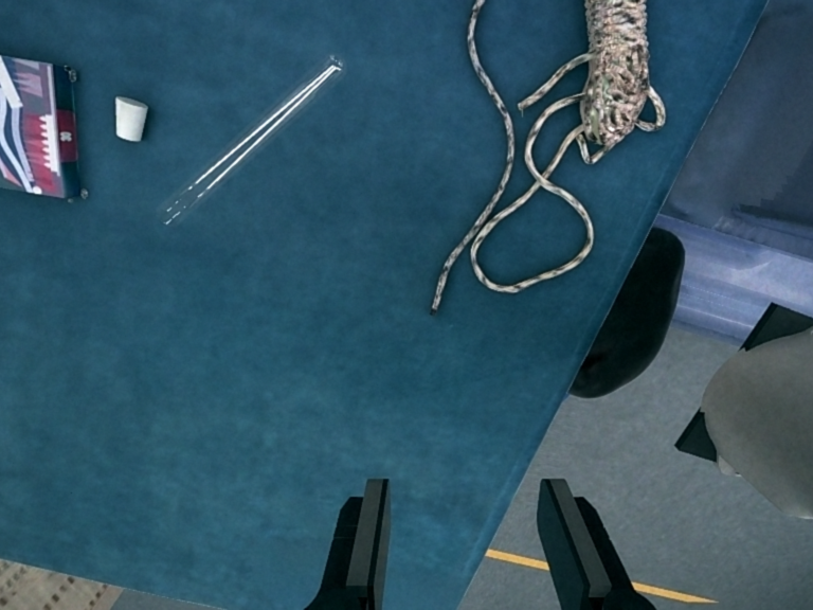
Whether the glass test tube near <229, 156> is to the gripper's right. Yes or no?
no
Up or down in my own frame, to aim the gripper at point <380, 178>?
up
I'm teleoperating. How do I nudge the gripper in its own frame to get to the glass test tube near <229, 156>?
16.4 centimetres to the left; 10.1 centimetres up; 23.9 centimetres forward
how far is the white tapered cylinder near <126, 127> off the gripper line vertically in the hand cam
12.2 centimetres up
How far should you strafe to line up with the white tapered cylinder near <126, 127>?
23.9 centimetres to the left
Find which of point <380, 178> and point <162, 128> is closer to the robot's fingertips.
point <380, 178>
